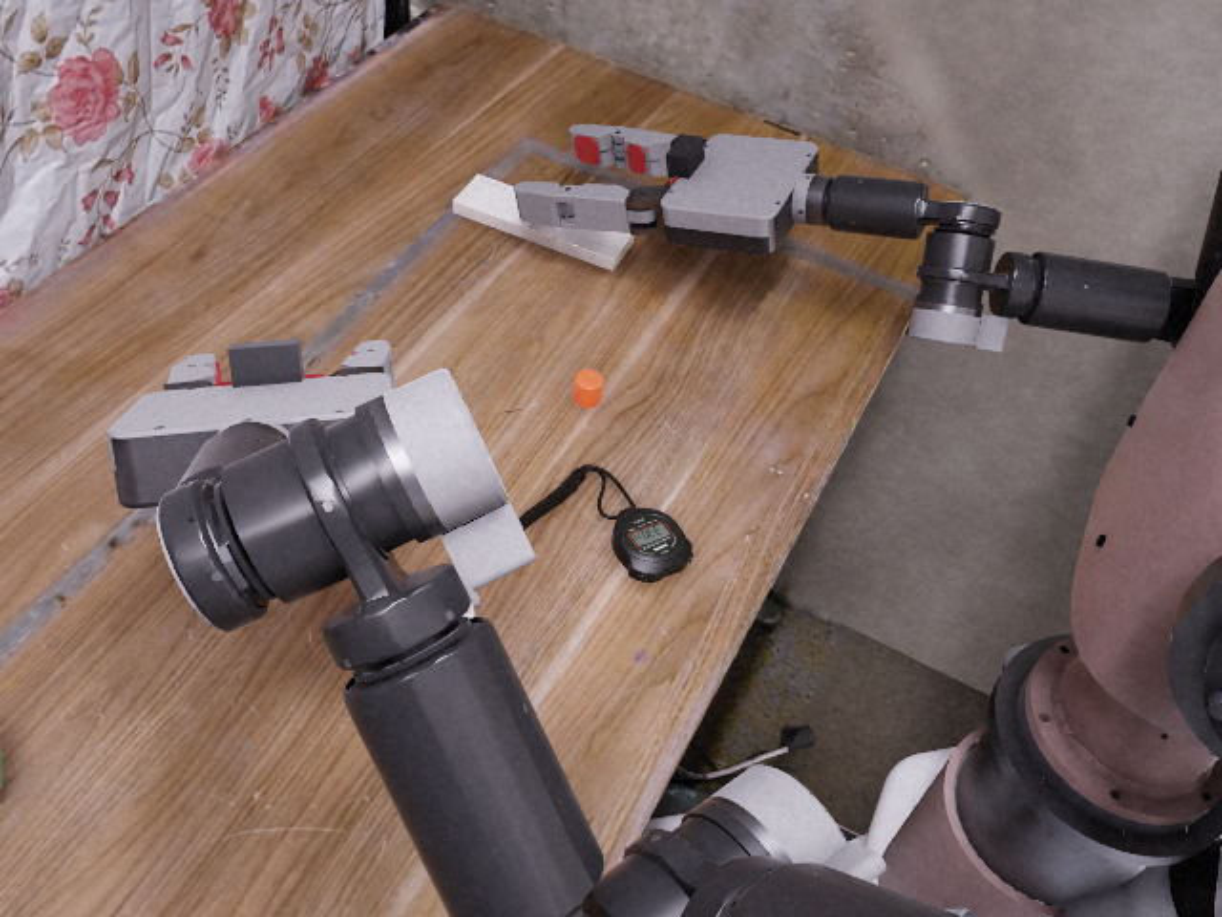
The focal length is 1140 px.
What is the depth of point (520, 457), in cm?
100.9
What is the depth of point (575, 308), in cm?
114.9
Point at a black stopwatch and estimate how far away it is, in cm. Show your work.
Position in the image: (659, 556)
Edges: (619, 561), (677, 524)
Size in pixels = √((677 − 619)² + (561 − 524)²) = 69 px
True size ≈ 6.0 cm
Distance = focal length × true size ÷ size in pixels = 1140 × 6.0 ÷ 69 = 99.1 cm
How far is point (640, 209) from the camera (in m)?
1.081
